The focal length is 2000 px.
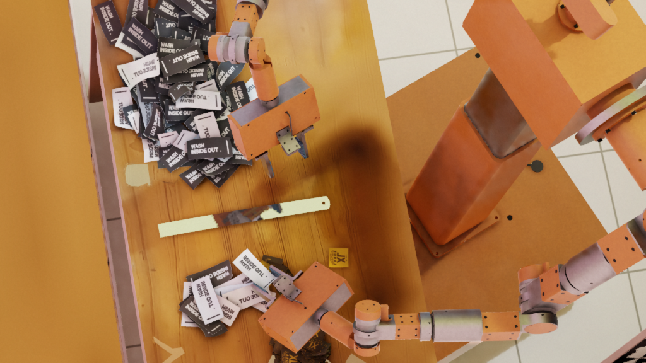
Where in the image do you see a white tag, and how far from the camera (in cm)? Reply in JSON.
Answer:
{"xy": [255, 270], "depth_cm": 376.7}

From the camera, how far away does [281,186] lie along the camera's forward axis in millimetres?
3894

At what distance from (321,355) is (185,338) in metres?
0.260

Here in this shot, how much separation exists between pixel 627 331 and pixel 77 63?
4.665 ft

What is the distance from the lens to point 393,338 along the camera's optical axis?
139.30 inches

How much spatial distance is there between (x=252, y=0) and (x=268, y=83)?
150 mm

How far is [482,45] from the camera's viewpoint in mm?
3486

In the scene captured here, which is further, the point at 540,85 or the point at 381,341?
the point at 381,341

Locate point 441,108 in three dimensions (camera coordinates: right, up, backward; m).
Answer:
(0.264, 0.163, -4.479)

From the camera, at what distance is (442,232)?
14.086 feet

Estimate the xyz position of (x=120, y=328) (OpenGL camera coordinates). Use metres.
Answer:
(-0.450, -0.327, -4.446)

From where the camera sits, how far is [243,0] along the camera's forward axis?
353.7 cm

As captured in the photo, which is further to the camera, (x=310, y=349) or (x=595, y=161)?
(x=595, y=161)

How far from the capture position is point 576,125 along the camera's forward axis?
342.0cm

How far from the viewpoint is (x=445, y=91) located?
4493 mm

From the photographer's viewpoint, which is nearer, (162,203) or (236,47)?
(236,47)

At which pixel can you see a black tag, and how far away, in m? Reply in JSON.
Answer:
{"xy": [204, 150], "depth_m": 3.874}

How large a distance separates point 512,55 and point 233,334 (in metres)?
0.815

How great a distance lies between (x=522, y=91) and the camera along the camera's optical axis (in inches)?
135.18
